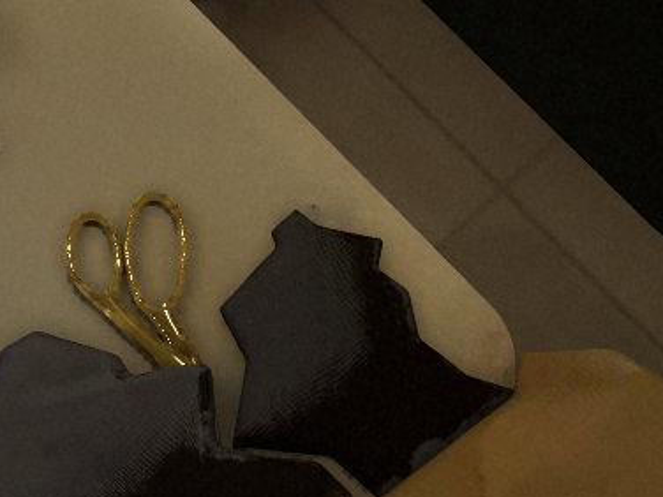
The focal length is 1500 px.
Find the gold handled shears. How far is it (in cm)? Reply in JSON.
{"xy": [177, 349], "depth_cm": 72.7}
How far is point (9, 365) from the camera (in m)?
0.713
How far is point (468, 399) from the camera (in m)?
0.724
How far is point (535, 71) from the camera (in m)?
1.546
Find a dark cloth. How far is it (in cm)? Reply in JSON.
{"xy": [335, 321], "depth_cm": 73.0}
